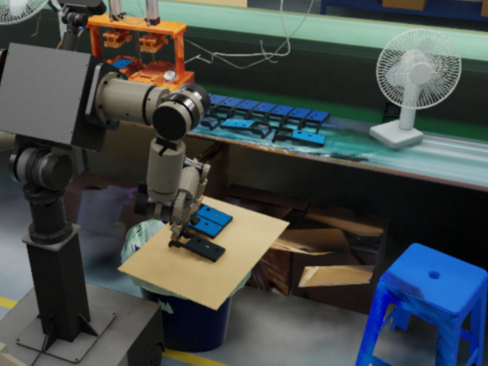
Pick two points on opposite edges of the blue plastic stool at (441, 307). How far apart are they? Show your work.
True size: about 41.2 cm
Opposite edges: (372, 303), (486, 311)
Size in the image = sqrt((486 - 372)^2 + (311 - 303)^2) = 114 px
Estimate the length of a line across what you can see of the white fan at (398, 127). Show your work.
True size: about 17.0 cm
Opposite edges: (371, 137), (414, 123)
Size in the image = sqrt((414 - 371)^2 + (137 - 123)^2) = 45 px
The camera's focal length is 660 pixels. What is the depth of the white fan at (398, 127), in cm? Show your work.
Depth = focal length * true size / size in the image = 660 * 17.0 / 45 = 249.3 cm
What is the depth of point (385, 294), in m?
2.248
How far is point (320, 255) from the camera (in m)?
2.714
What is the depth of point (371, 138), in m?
2.600
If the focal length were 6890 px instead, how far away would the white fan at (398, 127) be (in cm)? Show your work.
Depth = focal length * true size / size in the image = 6890 * 17.0 / 45 = 2602.9 cm
